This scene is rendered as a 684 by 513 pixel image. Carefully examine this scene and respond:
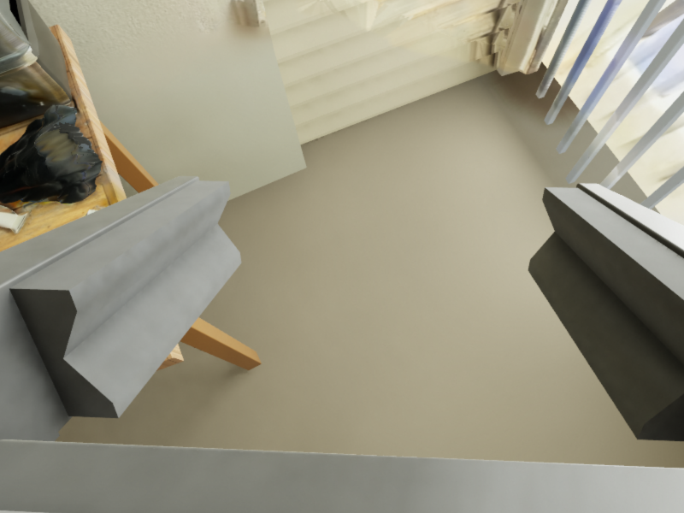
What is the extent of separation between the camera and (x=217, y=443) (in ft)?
3.916

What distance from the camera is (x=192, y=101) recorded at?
3.690ft

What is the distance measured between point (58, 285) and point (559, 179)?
1601 millimetres

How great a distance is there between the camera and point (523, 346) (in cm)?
121.1

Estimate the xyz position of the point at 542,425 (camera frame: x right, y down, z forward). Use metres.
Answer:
(0.581, 0.490, 1.118)

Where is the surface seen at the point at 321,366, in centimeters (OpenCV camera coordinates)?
(-5.4, 34.1, 125.0)

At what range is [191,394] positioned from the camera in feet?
4.126

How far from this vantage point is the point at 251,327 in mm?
1321

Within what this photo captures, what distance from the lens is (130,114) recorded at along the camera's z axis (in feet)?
3.568

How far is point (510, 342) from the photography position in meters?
1.220

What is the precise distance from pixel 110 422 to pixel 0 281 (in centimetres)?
144.0

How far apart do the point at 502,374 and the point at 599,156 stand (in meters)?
0.855

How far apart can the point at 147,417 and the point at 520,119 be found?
5.206 ft

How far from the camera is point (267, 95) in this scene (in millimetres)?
1201

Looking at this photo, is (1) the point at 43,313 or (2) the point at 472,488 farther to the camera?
(1) the point at 43,313

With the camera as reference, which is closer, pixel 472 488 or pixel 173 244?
pixel 472 488

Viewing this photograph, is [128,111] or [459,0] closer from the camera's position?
[128,111]
